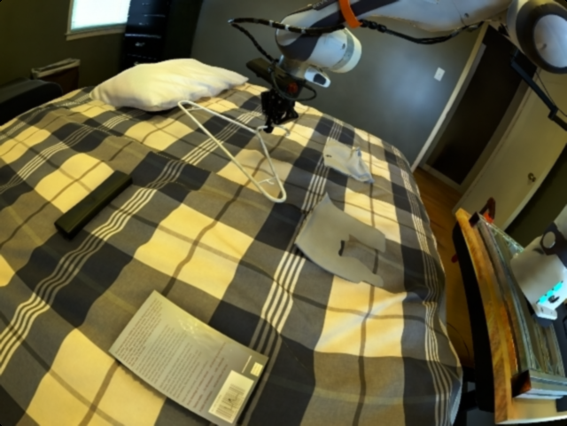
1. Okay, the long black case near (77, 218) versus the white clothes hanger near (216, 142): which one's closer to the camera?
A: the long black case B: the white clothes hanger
A: the long black case
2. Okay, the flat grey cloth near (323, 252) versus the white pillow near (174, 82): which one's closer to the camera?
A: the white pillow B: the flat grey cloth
B: the flat grey cloth
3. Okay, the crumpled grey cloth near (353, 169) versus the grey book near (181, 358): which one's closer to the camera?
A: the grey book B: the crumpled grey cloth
A: the grey book
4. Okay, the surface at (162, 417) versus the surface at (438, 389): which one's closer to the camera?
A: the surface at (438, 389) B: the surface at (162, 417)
B: the surface at (162, 417)
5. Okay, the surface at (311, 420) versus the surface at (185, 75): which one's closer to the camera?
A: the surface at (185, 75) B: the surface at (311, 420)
B: the surface at (311, 420)
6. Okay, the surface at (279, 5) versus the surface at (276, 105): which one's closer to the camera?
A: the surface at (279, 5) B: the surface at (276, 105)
B: the surface at (276, 105)
